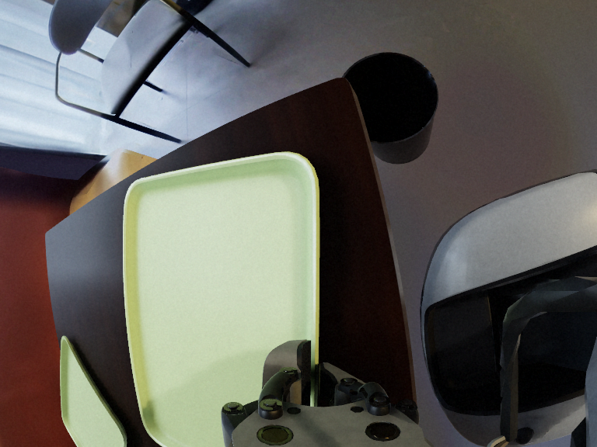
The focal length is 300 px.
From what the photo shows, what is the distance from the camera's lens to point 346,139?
19.7 centimetres

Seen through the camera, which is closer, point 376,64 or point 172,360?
point 172,360

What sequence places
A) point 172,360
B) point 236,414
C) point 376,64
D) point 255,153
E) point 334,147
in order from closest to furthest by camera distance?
1. point 236,414
2. point 334,147
3. point 255,153
4. point 172,360
5. point 376,64

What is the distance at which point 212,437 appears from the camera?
230 millimetres

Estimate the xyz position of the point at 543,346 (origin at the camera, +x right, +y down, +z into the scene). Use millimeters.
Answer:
(543, 273, 456)

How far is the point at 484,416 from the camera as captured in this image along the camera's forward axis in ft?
1.465

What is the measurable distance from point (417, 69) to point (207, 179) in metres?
0.680

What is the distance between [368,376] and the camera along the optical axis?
181mm

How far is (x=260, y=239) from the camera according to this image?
0.704 feet

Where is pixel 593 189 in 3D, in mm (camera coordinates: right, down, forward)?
(597, -68, 384)

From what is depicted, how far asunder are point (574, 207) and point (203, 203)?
639 mm

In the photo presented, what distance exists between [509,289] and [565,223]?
0.800 ft

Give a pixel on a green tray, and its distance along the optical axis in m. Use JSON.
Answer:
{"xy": [91, 417], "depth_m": 0.344}

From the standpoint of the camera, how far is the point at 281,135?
218mm

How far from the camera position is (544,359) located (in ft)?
1.453

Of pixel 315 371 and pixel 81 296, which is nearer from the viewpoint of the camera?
pixel 315 371

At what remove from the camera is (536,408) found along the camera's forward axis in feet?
1.263

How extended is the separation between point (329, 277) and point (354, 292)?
2.0cm
